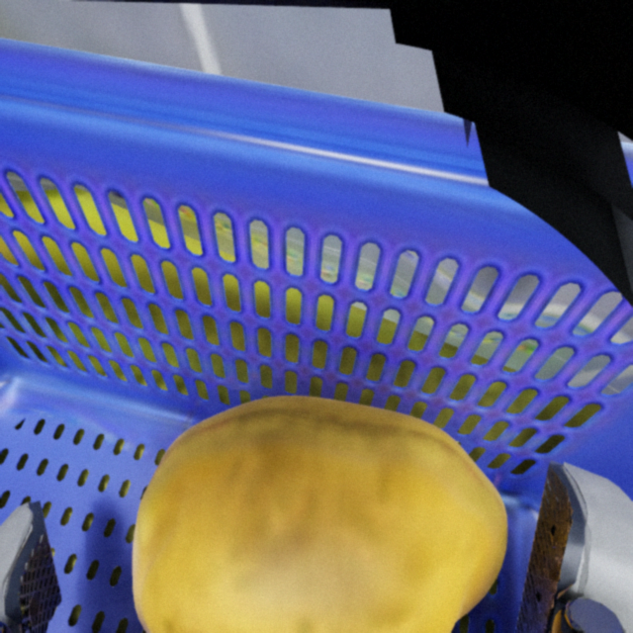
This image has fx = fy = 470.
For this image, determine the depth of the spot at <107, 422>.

159 millimeters

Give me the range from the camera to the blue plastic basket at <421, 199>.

73 millimeters

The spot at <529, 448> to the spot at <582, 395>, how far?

30 millimeters

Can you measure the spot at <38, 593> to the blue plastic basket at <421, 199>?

112 millimeters

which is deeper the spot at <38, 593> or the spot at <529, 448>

The spot at <529, 448>

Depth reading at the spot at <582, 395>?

102 millimeters

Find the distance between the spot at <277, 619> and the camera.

83 millimeters

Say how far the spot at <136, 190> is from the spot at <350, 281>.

43 millimeters

